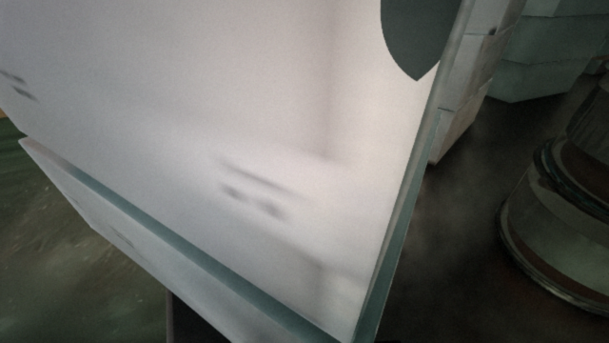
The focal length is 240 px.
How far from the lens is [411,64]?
0.442 feet

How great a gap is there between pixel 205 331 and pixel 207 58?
6.52 inches

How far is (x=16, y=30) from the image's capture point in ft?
0.16

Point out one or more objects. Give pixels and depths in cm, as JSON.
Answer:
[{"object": "clear round container", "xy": [566, 262], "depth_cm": 14.5}]

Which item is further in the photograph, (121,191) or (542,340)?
(542,340)

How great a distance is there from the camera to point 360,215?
0.080 ft

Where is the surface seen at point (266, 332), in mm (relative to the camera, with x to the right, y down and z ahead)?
(-9, 40, 58)

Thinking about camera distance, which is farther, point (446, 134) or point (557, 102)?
point (557, 102)

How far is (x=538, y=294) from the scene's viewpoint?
0.511 feet

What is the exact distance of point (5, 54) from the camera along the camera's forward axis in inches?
2.38

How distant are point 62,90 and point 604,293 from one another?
26.0 centimetres

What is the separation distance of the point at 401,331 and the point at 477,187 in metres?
0.18

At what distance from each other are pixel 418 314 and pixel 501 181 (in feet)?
0.63

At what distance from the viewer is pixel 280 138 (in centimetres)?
2.5

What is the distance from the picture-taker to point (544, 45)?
377mm

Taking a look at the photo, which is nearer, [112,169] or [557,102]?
[112,169]

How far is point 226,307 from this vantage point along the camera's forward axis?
6.8 cm

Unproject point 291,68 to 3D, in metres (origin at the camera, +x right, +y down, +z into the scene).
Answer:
(-0.001, -0.009, 0.020)
